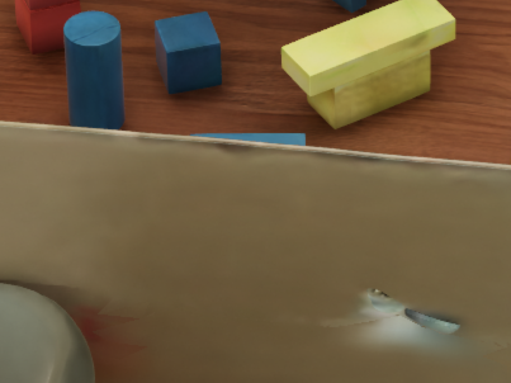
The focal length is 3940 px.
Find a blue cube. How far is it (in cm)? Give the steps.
Pixel: (174, 41)
Edge pixels: (181, 15), (195, 89)
Size in pixels = sqrt((195 - 181)**2 + (89 - 15)**2) = 75 px
Real size ~ 4.0 cm
Distance from the camera = focal length * real size / size in pixels = 3940 * 4.0 / 75 = 210.1 cm
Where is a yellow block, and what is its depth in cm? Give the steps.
Pixel: (372, 47)
Edge pixels: (289, 74), (447, 11)
Size in pixels = sqrt((447 - 289)**2 + (74 - 11)**2) = 170 px
Real size ~ 9.2 cm
Distance from the camera = focal length * real size / size in pixels = 3940 * 9.2 / 170 = 213.2 cm
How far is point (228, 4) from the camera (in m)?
2.148
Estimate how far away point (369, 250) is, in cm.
185.7
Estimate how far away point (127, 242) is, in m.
1.882
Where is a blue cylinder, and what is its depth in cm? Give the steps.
Pixel: (103, 79)
Edge pixels: (66, 72), (122, 69)
Size in pixels = sqrt((122 - 66)**2 + (72 - 69)**2) = 56 px
Real size ~ 2.9 cm
Distance from the camera = focal length * real size / size in pixels = 3940 * 2.9 / 56 = 204.0 cm
